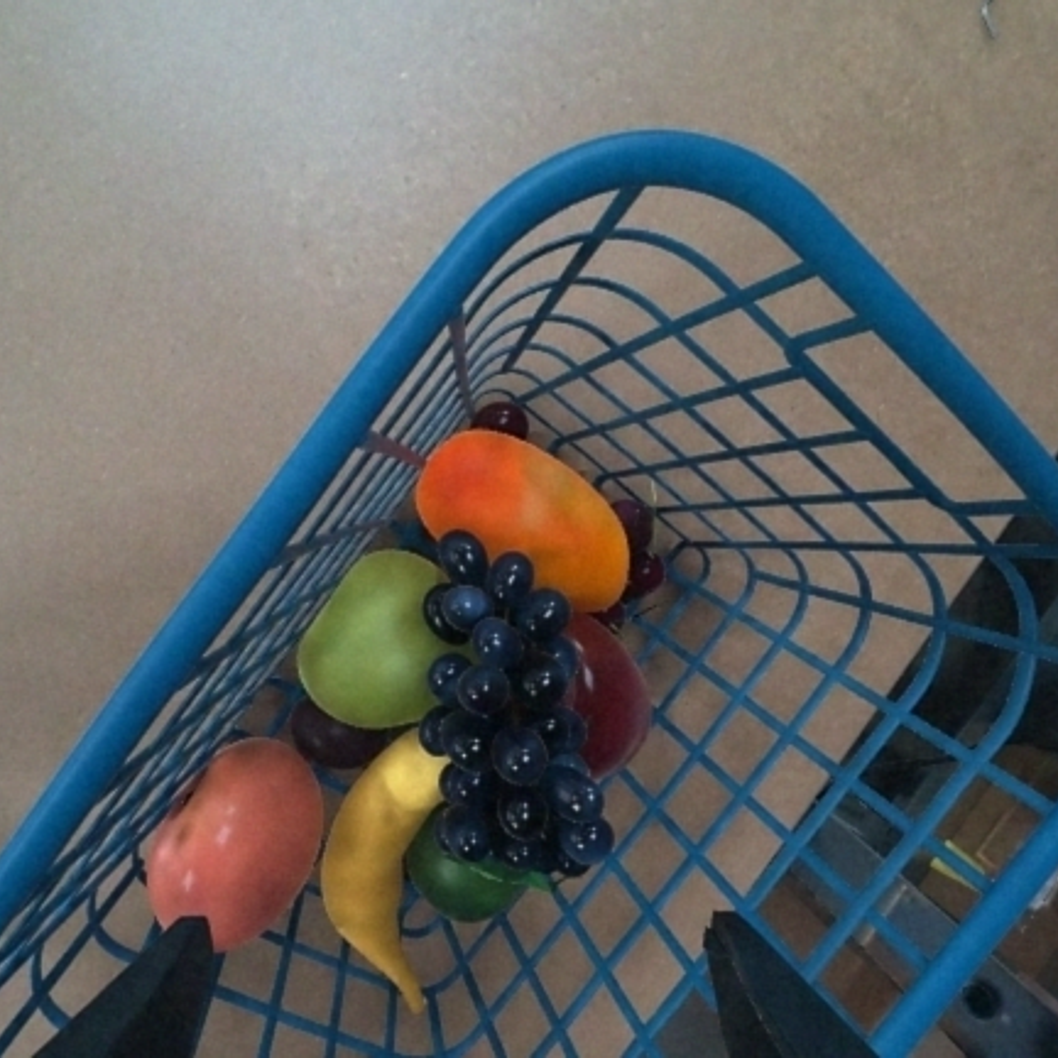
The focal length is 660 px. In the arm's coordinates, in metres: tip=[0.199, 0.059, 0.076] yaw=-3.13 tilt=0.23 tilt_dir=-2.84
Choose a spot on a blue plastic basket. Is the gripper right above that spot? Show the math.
Blue plastic basket: pixel (295, 493)
Spot straight below the gripper: (397, 631)
Gap right in the picture ≈ -0.026 m
Gap up in the picture ≈ 0.069 m
Picture right, in the arm's axes = (cos(yaw), sin(yaw)) = (cos(-3.13), sin(-3.13)) = (-1.000, -0.012)
Picture up, in the arm's axes = (-sin(yaw), cos(yaw)) = (0.012, -1.000)
Move = gap right * picture right + gap up * picture up = -0.026 * (-1.000, -0.012) + 0.069 * (0.012, -1.000) = (0.027, -0.069) m
Target = tip + move = (0.199, 0.059) + (0.027, -0.069) = (0.226, -0.010) m
Distance to move = sqrt(0.027^2 + (-0.069)^2) = 0.074 m
Lined up (within 0.02 m)? 0.074 >= 0.02, so no
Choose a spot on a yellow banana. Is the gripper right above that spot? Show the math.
Yellow banana: pixel (371, 900)
Spot straight below the gripper: (397, 631)
Gap right in the picture ≈ -0.014 m
Gap up in the picture ≈ -0.137 m
Picture right, in the arm's axes = (cos(yaw), sin(yaw)) = (cos(-3.13), sin(-3.13)) = (-1.000, -0.012)
Picture up, in the arm's axes = (-sin(yaw), cos(yaw)) = (0.012, -1.000)
Move = gap right * picture right + gap up * picture up = -0.014 * (-1.000, -0.012) + (-0.137) * (0.012, -1.000) = (0.012, 0.137) m
Target = tip + move = (0.199, 0.059) + (0.012, 0.137) = (0.211, 0.196) m
Distance to move = sqrt(0.012^2 + 0.137^2) = 0.138 m
Lined up (within 0.02 m)? 0.138 >= 0.02, so no
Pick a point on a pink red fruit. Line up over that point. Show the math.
Pink red fruit: pixel (243, 875)
Spot straight below the gripper: (397, 631)
Gap right in the picture ≈ -0.058 m
Gap up in the picture ≈ -0.082 m
Picture right, in the arm's axes = (cos(yaw), sin(yaw)) = (cos(-3.13), sin(-3.13)) = (-1.000, -0.012)
Picture up, in the arm's axes = (-sin(yaw), cos(yaw)) = (0.012, -1.000)
Move = gap right * picture right + gap up * picture up = -0.058 * (-1.000, -0.012) + (-0.082) * (0.012, -1.000) = (0.057, 0.083) m
Target = tip + move = (0.199, 0.059) + (0.057, 0.083) = (0.256, 0.142) m
Distance to move = sqrt(0.057^2 + 0.083^2) = 0.101 m
Lined up to begin with (within 0.02 m)? 0.101 >= 0.02, so no
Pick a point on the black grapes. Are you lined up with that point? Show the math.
Black grapes: pixel (517, 797)
Spot straight below the gripper: (397, 631)
Gap right in the picture ≈ 0.034 m
Gap up in the picture ≈ -0.042 m
Picture right, in the arm's axes = (cos(yaw), sin(yaw)) = (cos(-3.13), sin(-3.13)) = (-1.000, -0.012)
Picture up, in the arm's axes = (-sin(yaw), cos(yaw)) = (0.012, -1.000)
Move = gap right * picture right + gap up * picture up = 0.034 * (-1.000, -0.012) + (-0.042) * (0.012, -1.000) = (-0.035, 0.042) m
Target = tip + move = (0.199, 0.059) + (-0.035, 0.042) = (0.164, 0.101) m
Distance to move = sqrt((-0.035)^2 + 0.042^2) = 0.055 m
Lined up (within 0.02 m)? 0.055 >= 0.02, so no
